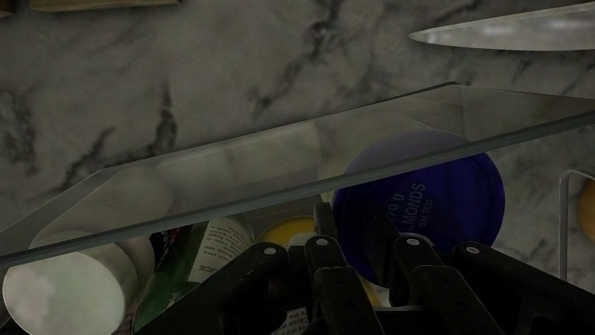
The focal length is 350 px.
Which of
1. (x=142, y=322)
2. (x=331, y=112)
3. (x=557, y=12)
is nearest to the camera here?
(x=557, y=12)

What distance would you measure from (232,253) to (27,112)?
156mm

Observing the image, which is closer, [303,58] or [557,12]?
[557,12]

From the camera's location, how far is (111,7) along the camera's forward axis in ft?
0.657

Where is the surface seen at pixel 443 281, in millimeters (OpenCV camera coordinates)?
(39, 31, 95)

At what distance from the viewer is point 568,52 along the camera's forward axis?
232 mm

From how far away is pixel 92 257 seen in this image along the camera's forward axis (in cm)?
13.7

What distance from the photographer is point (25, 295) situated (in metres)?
0.140

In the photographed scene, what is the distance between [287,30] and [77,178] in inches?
6.51

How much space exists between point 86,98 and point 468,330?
0.231 meters

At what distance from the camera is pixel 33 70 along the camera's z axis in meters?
0.210

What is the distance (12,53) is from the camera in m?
0.207

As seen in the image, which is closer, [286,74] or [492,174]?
[492,174]

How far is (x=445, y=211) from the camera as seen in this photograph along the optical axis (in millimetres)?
179

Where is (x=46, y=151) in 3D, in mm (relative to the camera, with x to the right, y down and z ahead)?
(-159, -10, 225)

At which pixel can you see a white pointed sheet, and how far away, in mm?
(578, 35), 126 mm

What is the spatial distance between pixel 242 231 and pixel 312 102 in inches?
3.64

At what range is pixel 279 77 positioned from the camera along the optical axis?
0.222m
